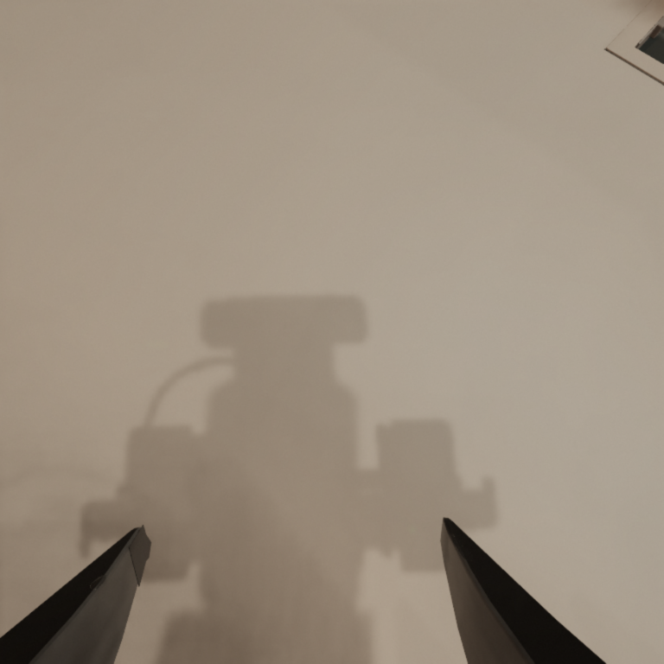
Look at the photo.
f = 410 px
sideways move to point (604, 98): Right by 18.7cm.
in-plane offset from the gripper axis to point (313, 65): Right by 0.2cm; up by 14.9cm.
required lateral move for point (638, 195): Right.
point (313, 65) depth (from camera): 26.5cm.
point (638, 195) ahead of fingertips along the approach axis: 17.2cm.
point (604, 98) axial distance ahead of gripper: 21.6cm.
